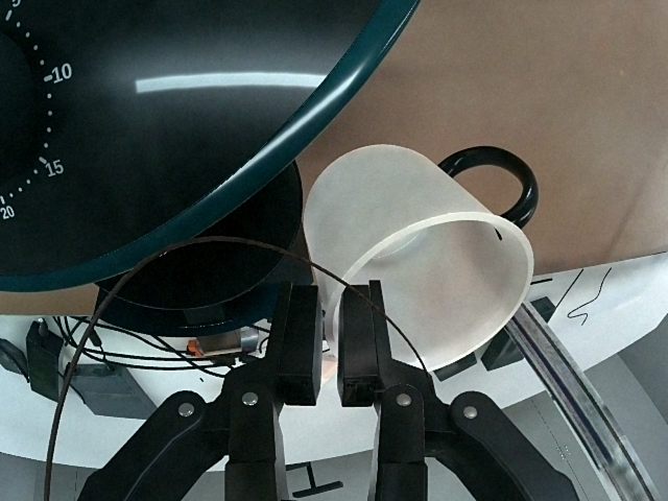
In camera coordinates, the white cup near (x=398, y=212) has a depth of 11.8cm.
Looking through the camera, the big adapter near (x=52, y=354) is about 37.9cm away.
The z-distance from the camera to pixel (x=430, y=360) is 16.6cm.
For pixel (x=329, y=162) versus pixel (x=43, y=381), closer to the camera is pixel (x=329, y=162).
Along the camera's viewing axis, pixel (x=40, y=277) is 6.7cm out.
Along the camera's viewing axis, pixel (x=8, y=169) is 4.3cm out.
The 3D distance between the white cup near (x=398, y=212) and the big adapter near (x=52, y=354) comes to 55.9cm.
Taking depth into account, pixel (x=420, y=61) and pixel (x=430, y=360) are 29.1cm apart.
